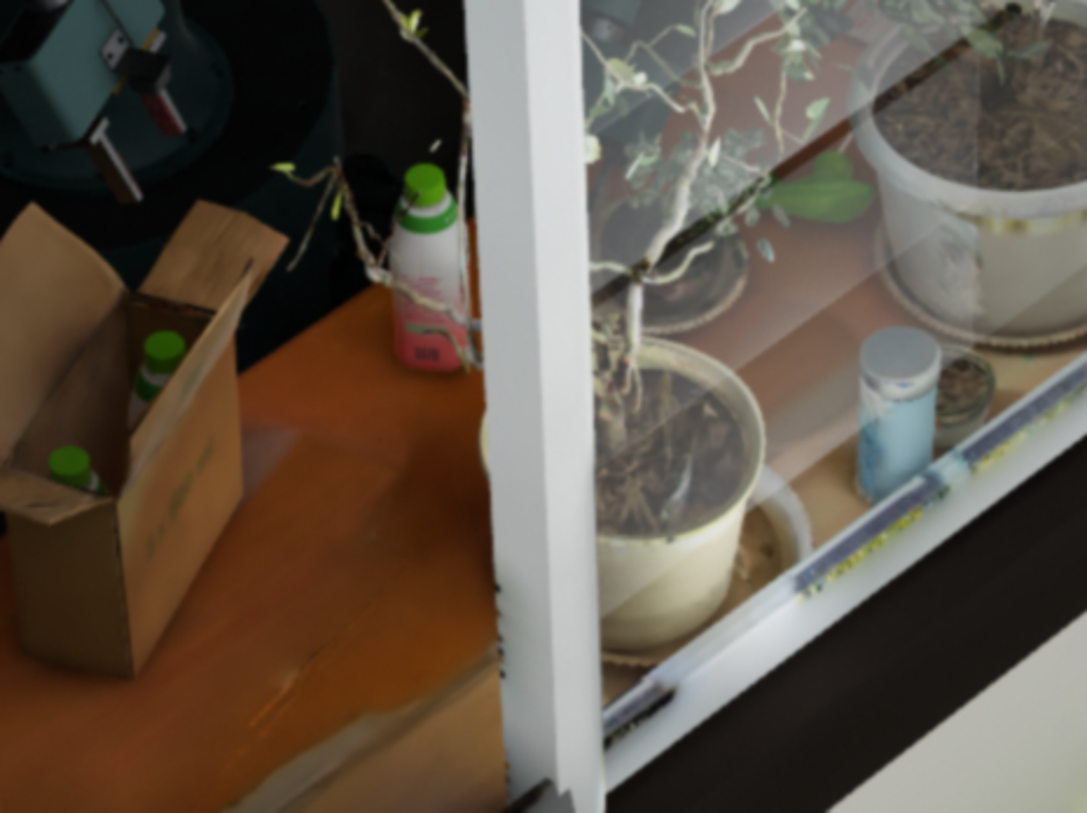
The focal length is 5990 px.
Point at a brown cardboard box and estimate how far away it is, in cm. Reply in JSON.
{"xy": [31, 309], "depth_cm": 444.5}
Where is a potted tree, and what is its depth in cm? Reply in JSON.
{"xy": [412, 31], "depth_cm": 430.9}
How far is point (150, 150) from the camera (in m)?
5.137
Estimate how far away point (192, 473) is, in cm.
449.9
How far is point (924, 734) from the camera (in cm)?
463.6
